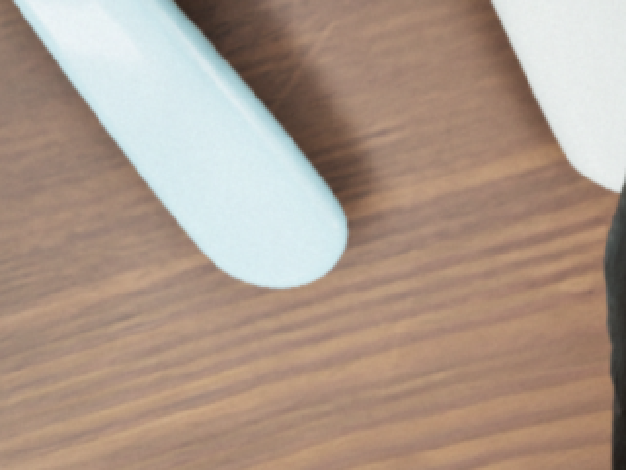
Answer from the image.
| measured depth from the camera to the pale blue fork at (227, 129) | 17.2 centimetres. |
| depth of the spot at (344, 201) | 19.3 centimetres. |
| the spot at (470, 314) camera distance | 20.7 centimetres. |
